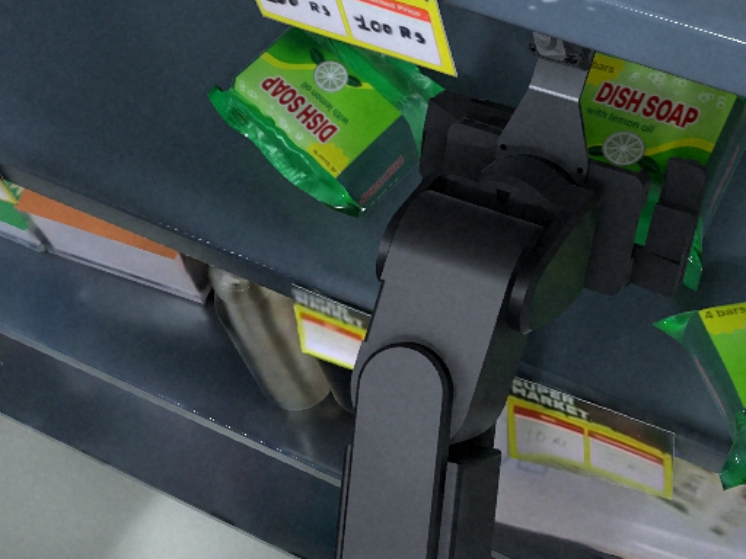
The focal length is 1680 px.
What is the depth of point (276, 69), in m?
1.038
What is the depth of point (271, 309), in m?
1.253
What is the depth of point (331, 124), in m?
1.008
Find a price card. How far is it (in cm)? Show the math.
Position in the image: (558, 427)
Endpoints: (507, 415), (672, 459)
Span in the image = sqrt((672 - 507)^2 + (459 - 415)^2) = 171 px
Real span: about 10.2 cm
Depth = focal length * real span / span in the image = 1680 * 10.2 / 171 = 100.2 cm
